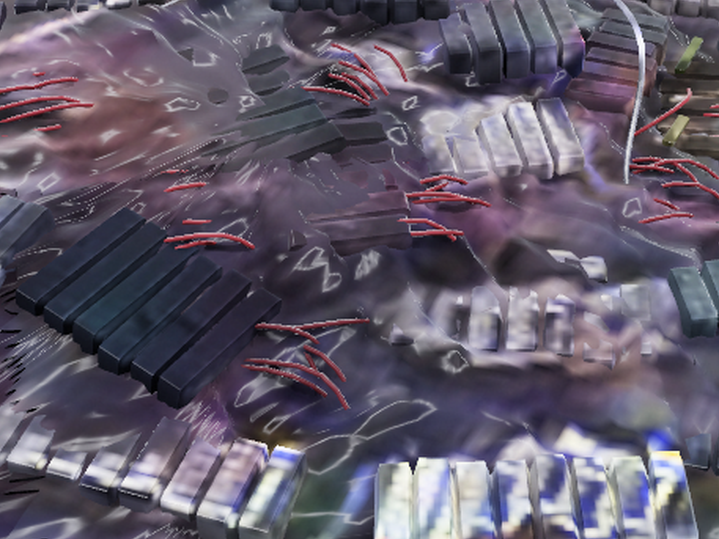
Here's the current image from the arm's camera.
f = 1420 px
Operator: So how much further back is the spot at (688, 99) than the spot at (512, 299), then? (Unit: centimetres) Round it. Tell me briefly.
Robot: Estimated 3 centimeters.
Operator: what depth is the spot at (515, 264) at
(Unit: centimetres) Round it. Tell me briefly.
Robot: The spot at (515, 264) sits about 21 centimeters away.
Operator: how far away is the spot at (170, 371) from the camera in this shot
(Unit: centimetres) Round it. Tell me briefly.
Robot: 19 centimeters.
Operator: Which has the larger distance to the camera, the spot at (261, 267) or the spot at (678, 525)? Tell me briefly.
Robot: The spot at (261, 267), by depth.
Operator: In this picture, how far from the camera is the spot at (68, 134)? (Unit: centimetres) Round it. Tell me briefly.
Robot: 22 centimeters or so.
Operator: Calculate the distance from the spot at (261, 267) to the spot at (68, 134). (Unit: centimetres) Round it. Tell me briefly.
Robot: Roughly 4 centimeters.
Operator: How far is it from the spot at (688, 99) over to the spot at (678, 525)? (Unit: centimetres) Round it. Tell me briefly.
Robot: 9 centimeters
